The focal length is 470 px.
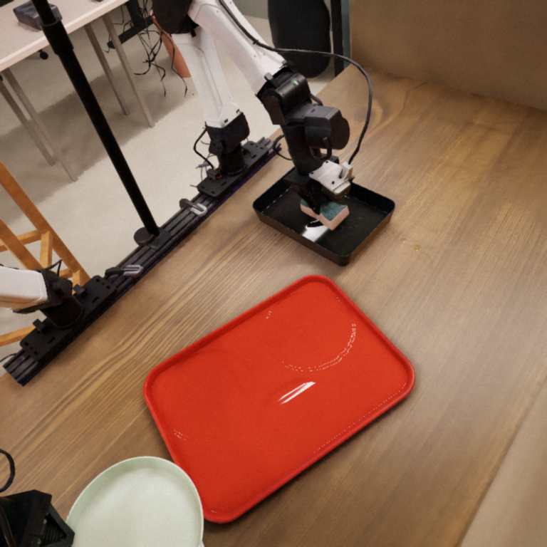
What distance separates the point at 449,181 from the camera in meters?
1.044

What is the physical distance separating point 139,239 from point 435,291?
2.046ft

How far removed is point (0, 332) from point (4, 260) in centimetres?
43.2

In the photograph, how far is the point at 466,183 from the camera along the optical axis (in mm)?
1033

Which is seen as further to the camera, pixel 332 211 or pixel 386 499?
pixel 332 211

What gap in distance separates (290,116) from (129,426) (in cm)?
61.4

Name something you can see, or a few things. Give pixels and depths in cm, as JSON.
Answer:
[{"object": "red tray", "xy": [284, 383], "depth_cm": 80.6}]

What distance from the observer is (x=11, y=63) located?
1.882 meters

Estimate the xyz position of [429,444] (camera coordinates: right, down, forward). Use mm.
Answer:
(237, 260, 713)

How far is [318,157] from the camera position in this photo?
0.906 m

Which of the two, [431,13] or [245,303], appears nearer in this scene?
[245,303]

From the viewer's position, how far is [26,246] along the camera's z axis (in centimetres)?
226.0

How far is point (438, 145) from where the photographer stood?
112.3 cm

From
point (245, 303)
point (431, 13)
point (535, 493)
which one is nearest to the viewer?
point (535, 493)

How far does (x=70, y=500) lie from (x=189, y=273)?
1.518 feet

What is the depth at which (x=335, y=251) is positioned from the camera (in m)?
0.964

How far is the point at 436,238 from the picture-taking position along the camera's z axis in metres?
0.952

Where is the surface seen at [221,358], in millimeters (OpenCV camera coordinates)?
(-96, 155, 858)
